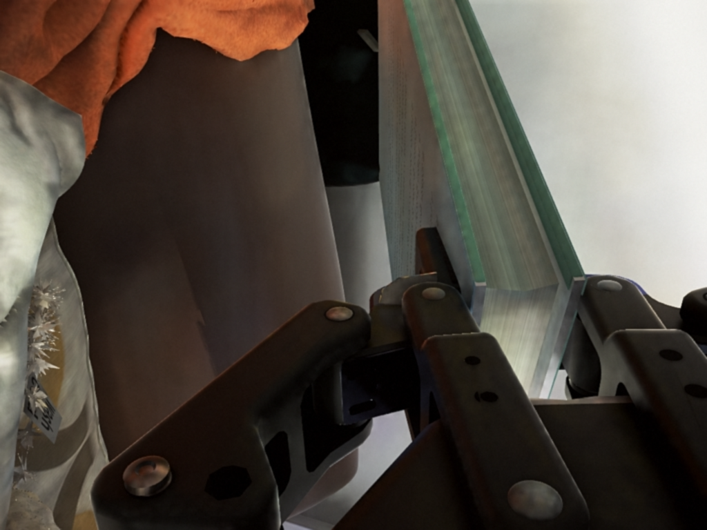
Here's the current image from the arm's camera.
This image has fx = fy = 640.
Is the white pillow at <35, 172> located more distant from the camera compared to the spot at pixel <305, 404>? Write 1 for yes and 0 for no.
1
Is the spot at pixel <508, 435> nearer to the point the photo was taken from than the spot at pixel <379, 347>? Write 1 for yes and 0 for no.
1
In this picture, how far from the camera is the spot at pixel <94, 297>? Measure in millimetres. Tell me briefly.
Approximately 410 mm.
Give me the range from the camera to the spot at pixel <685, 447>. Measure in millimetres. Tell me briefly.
Looks like 77 mm.
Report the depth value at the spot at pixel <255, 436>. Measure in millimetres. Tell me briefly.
Estimated at 88 mm.
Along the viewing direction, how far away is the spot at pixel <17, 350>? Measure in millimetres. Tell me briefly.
Around 215 mm.
